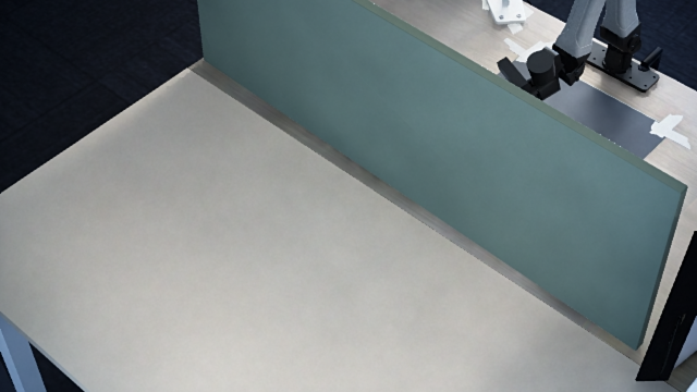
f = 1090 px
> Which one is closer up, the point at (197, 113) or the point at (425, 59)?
It's the point at (425, 59).
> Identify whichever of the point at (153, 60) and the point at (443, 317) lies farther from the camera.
The point at (153, 60) is the more distant one.
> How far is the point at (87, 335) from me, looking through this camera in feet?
Approximately 6.7 ft.
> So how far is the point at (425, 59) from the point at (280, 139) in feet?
approx 1.7 ft
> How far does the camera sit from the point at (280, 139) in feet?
Estimated at 7.9 ft.
